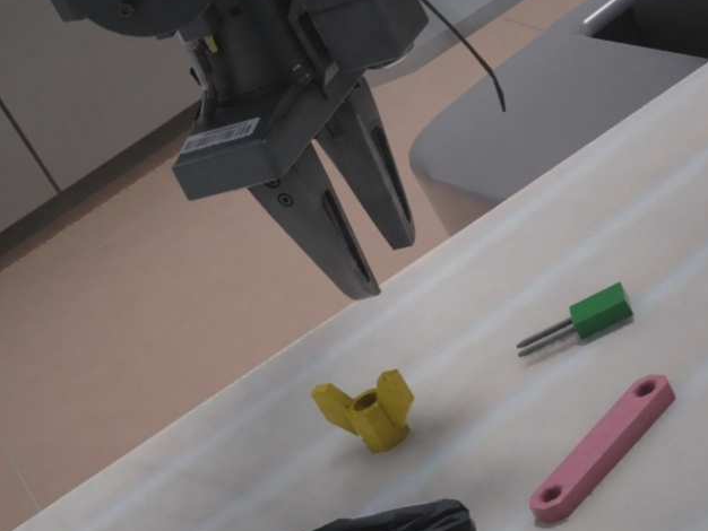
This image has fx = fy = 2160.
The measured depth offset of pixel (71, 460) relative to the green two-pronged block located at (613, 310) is 131.5 cm.
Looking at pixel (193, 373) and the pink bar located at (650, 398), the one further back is pixel (193, 373).
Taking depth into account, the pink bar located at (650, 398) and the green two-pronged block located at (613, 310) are 8.6 cm apart.
